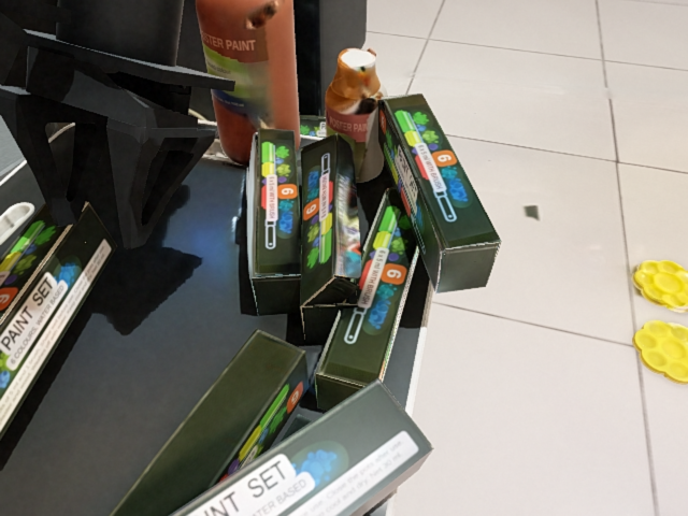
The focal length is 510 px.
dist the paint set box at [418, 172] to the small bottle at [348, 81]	11.0 cm.
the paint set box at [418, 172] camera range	35.5 cm.
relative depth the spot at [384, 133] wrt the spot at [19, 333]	12.7 cm.
